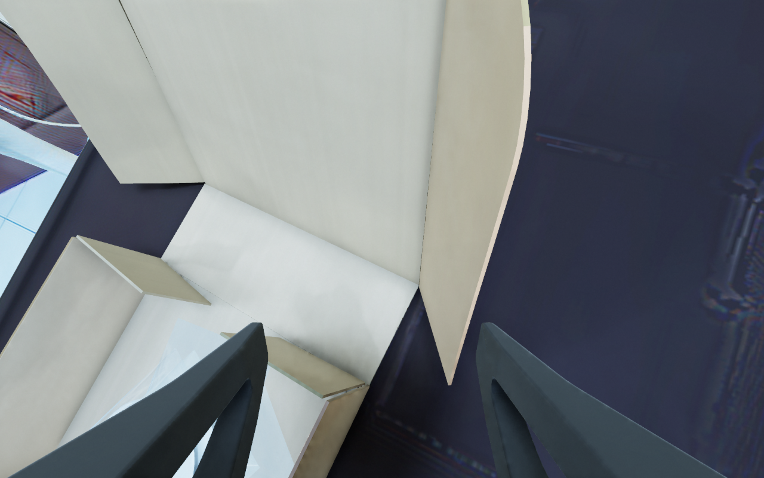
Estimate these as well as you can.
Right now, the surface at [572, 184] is twenty centimetres from the gripper tips.
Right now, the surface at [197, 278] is twenty-four centimetres from the gripper tips.
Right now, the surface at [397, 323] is fifteen centimetres from the gripper tips.
